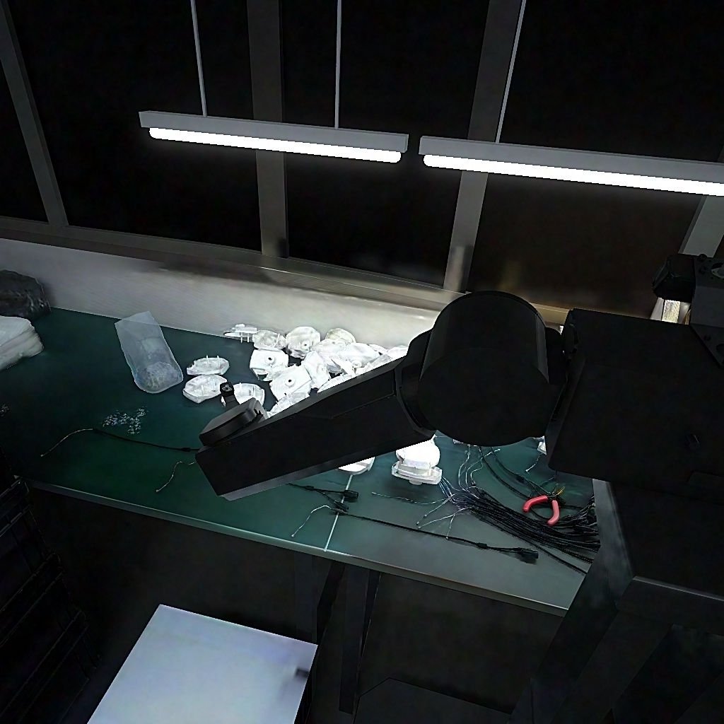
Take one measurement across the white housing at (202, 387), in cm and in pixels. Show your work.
Real size ≈ 12.1 cm
Endpoints: (183, 394), (226, 379)
Size in pixels = sqrt((226 - 183)^2 + (394 - 379)^2) = 46 px
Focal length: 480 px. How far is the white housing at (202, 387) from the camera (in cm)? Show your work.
Depth = focal length * real size / size in pixels = 480 * 12.1 / 46 = 126.3 cm
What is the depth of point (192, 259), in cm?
157.8
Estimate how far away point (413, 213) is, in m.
1.384
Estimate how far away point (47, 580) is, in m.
1.152
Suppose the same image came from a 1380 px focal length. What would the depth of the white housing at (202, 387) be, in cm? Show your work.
Depth = focal length * real size / size in pixels = 1380 * 12.1 / 46 = 363.0 cm
